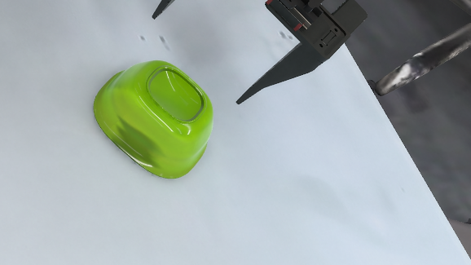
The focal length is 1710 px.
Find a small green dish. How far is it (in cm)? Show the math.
Location: (141, 106)
Opposite edges: (113, 76), (202, 155)
Apparent size = sqrt((202 - 113)^2 + (155 - 76)^2) = 119 px
Actual size ≈ 9.4 cm
Depth = focal length * actual size / apparent size = 1710 * 9.4 / 119 = 135.1 cm
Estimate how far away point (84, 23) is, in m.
1.392
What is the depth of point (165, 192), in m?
1.327
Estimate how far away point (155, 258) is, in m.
1.279
